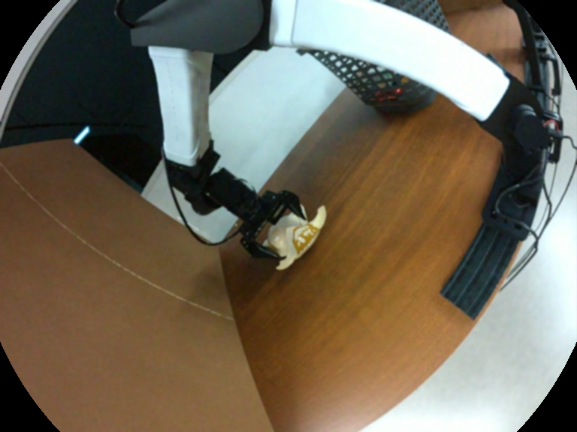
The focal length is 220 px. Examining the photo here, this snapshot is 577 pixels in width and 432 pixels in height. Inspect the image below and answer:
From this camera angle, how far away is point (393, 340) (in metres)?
0.233

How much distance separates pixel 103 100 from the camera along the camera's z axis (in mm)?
530

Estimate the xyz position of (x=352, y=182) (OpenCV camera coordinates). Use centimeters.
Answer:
(14.5, -7.5, 47.1)

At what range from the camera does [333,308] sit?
1.100 ft

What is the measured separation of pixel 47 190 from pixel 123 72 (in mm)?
548

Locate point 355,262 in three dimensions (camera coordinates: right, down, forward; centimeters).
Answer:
(11.5, 8.1, 35.4)

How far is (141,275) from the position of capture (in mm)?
388

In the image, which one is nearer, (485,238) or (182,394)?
(485,238)

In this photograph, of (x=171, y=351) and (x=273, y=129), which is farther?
(x=273, y=129)

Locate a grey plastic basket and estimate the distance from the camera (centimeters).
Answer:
[410, 101], 39.2 centimeters

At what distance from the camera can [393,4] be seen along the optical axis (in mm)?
240

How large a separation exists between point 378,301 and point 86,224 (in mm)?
605

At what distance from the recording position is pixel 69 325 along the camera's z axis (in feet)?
0.529

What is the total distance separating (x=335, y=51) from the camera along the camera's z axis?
5.16 inches

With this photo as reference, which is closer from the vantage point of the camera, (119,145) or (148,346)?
(148,346)

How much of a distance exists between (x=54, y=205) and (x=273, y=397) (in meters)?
0.606

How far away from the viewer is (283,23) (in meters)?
0.112

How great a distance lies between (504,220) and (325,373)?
1.064ft
